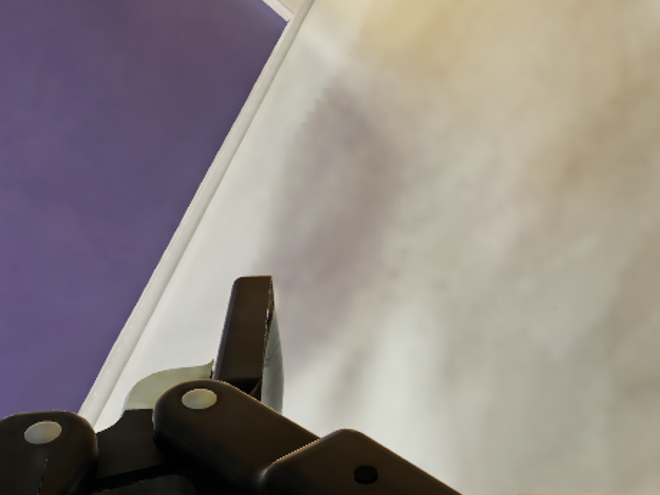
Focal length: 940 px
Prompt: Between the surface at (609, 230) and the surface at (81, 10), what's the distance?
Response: approximately 0.861m

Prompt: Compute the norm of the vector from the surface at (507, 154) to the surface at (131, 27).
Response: approximately 0.748m

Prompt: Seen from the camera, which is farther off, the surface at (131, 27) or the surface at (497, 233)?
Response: the surface at (131, 27)

